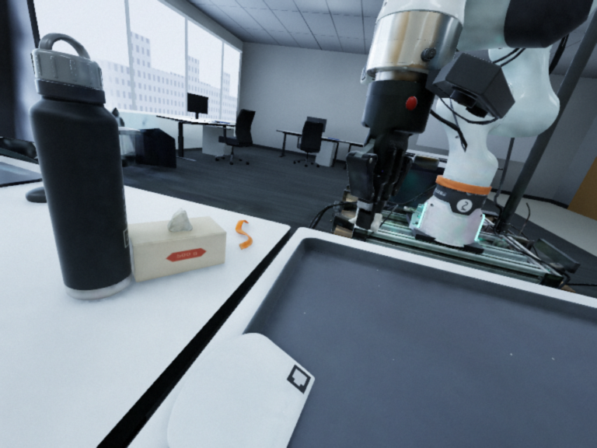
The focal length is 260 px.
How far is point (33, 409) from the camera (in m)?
0.205
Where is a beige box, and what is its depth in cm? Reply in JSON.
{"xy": [175, 250], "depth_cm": 37.9}
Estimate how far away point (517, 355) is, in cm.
32.8
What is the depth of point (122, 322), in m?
0.297
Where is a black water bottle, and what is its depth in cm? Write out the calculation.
Pixel: (82, 220)
Endpoints: (65, 83), (110, 296)
Size in pixels = √((110 - 65)² + (296 - 83)²) = 218 px
Real size ≈ 23.9 cm
Distance = focal length · real size / size in pixels = 260 · 23.9 / 218 = 28.5 cm
